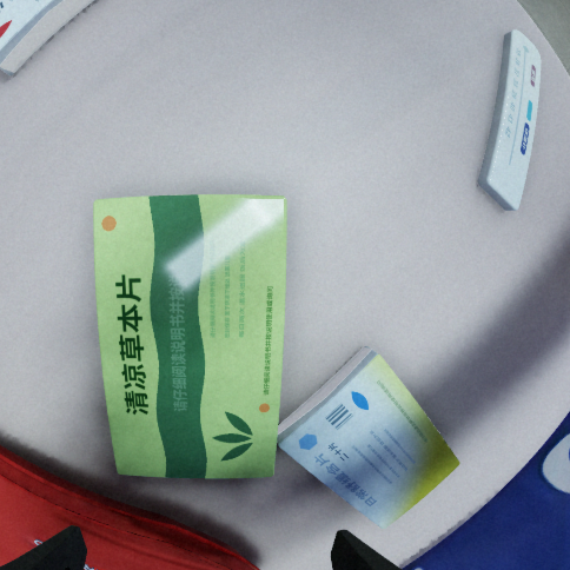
Measured from the camera, the white thermometer at <518, 68> is 15.5 cm away.
The surface at <75, 39> and the white thermometer at <518, 68> are 25.7 cm apart.
Measured from the camera, the surface at <312, 339> is 15.7 cm away.
The camera sees the surface at <329, 80> at a depth of 14.5 cm.
